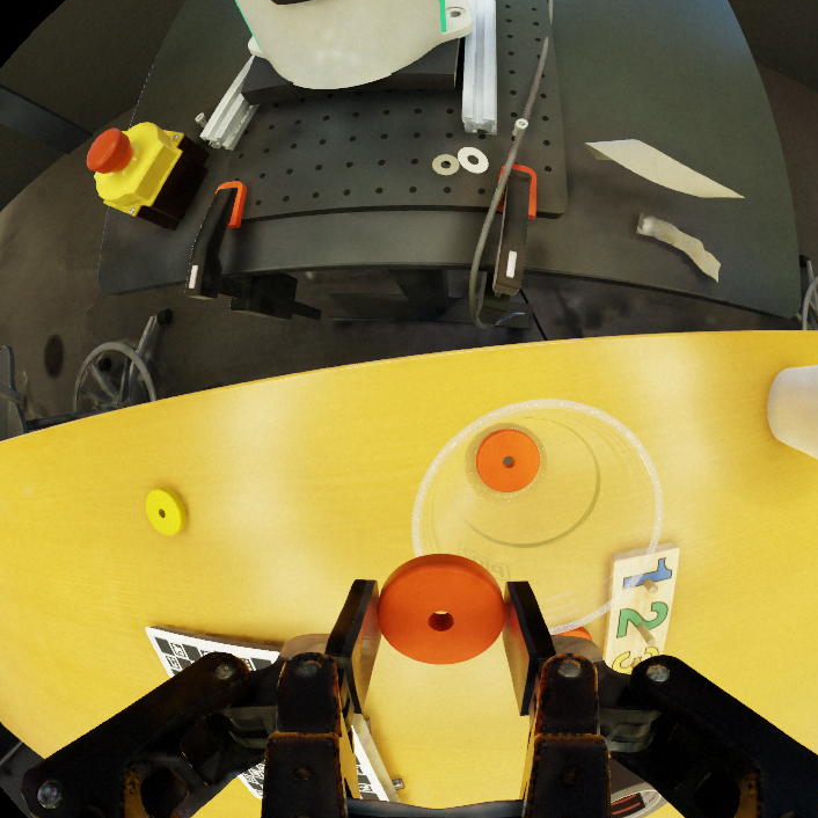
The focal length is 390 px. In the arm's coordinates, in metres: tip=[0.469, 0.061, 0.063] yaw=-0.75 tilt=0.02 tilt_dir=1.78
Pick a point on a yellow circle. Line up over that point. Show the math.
Yellow circle: pixel (165, 502)
Spot straight below the gripper: (444, 545)
Gap right in the picture: about -0.211 m
Gap up in the picture: about -0.019 m, after correcting for the viewing angle (in raw pixels, the point is above the landing spot)
Picture right, in the arm's axes = (cos(yaw), sin(yaw)) = (cos(-0.75), sin(-0.75)) = (0.732, -0.682)
Picture up, in the arm's axes = (-sin(yaw), cos(yaw)) = (0.682, 0.732)
Move = gap right * picture right + gap up * picture up = -0.211 * (0.732, -0.682) + (-0.019) * (0.682, 0.732) = (-0.167, 0.130) m
Goal = tip + move = (0.469, 0.061) + (-0.167, 0.130) = (0.302, 0.191) m
Length of the move = sqrt((-0.167)^2 + 0.130^2) = 0.212 m
Lined up already (within 0.02 m)? 0.212 >= 0.02, so no
